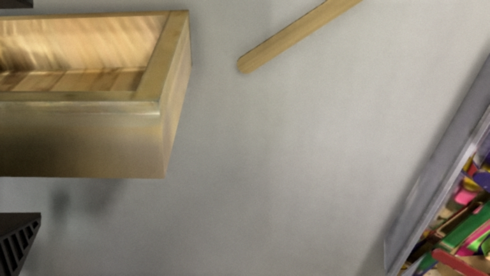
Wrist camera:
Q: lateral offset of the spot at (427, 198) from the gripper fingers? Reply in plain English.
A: That's 18 cm to the right.
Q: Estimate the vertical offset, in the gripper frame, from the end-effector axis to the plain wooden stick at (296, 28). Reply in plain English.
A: The gripper should go 4 cm up.
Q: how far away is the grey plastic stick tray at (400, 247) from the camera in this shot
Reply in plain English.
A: Somewhere near 31 cm.
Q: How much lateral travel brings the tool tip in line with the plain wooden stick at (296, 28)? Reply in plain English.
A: It's 11 cm to the right.
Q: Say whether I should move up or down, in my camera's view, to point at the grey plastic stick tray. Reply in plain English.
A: The answer is down.
